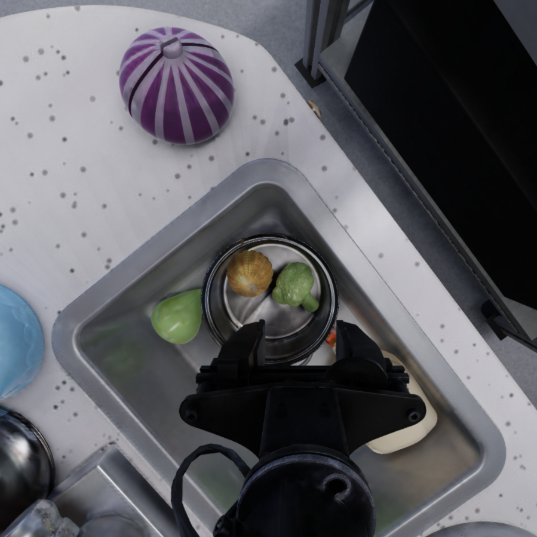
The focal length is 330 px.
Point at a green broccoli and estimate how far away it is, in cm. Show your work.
Location: (292, 284)
Opposite edges: (293, 306), (305, 263)
Apparent span = √((305 − 293)² + (306 − 263)²) = 45 px
Real span ≈ 3.4 cm
Distance from the camera = focal length × real span / apparent span = 330 × 3.4 / 45 = 24.9 cm
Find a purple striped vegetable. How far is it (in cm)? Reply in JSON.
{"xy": [173, 79], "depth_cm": 14.4}
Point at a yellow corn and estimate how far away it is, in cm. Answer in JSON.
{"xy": [244, 271], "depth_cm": 22.9}
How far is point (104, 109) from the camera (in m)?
0.192
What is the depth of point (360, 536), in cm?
8.6
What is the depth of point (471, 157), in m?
0.368
